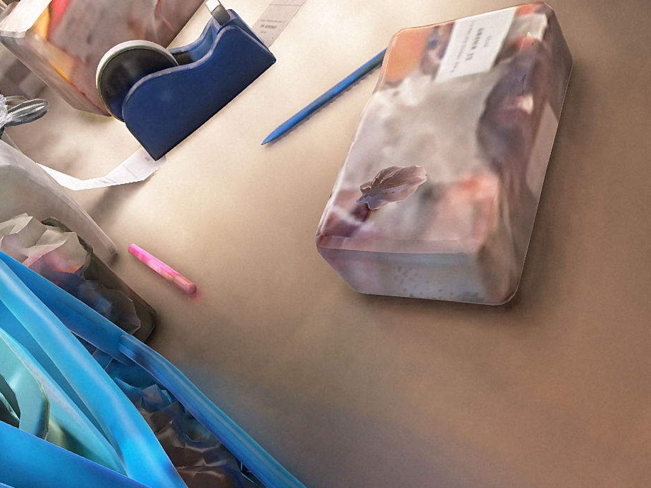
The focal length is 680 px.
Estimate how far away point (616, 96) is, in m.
0.403
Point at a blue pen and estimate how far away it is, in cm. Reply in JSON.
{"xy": [379, 60], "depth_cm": 55.0}
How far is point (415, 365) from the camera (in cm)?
38.0
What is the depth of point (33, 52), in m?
0.729
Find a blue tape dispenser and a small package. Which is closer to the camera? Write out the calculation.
Blue tape dispenser: pixel (150, 108), depth: about 64.3 cm
Small package: pixel (439, 97), depth: about 40.3 cm
Comparison: 40.3 < 64.3
Closer to the camera: small package
